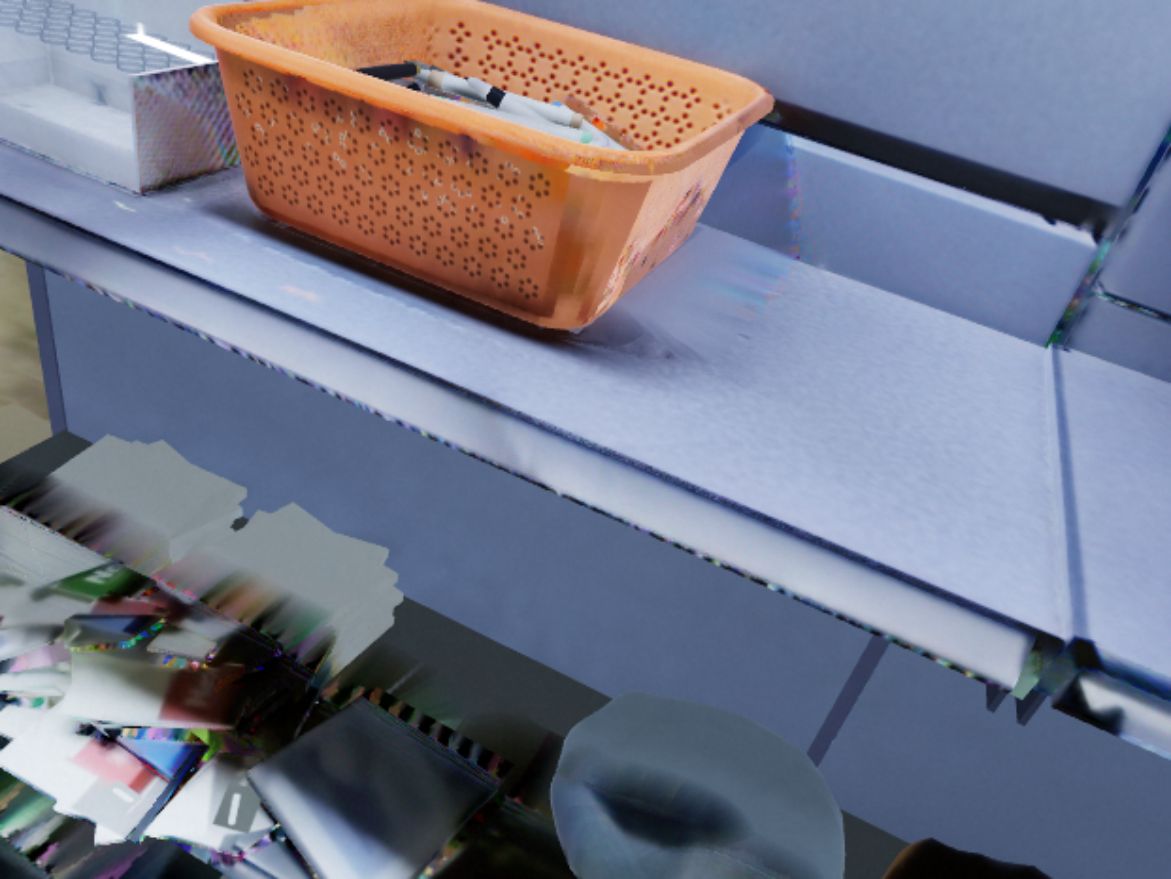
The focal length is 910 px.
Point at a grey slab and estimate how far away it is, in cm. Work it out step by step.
Pixel: (362, 808)
Edges: (300, 852), (460, 733)
Size in pixels = √((460 − 300)² + (852 − 733)²) = 199 px
Actual size ≈ 15.4 cm
Depth = focal length × actual size ÷ size in pixels = 910 × 15.4 ÷ 199 = 70.4 cm
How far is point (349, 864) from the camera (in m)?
0.67
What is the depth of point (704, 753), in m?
0.65
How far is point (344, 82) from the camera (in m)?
0.40
